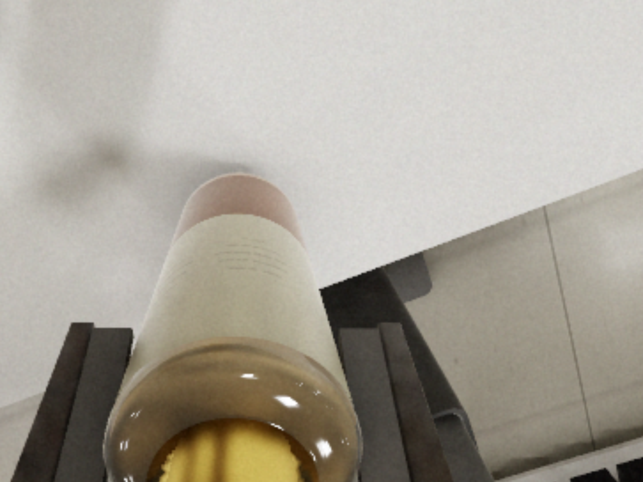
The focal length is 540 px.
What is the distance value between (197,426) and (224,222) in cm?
6.6

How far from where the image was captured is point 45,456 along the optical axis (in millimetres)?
78

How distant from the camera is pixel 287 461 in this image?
2.81 inches

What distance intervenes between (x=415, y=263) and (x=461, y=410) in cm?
78.1

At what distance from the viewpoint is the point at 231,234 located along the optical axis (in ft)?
0.405

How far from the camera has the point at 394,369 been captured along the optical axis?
0.322 feet

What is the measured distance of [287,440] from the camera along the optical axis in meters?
0.076

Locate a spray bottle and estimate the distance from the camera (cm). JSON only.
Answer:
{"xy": [236, 408], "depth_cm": 7.5}

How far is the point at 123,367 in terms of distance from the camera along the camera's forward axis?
0.093 m

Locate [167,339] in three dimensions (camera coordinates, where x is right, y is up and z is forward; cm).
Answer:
(-2.5, -1.6, 8.4)

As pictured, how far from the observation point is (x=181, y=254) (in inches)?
4.80

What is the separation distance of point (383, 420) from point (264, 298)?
1.13 inches

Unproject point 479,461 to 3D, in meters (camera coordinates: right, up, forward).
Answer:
(0.172, -0.251, 0.625)

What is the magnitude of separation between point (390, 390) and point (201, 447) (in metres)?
0.038

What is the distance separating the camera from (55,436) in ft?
0.265
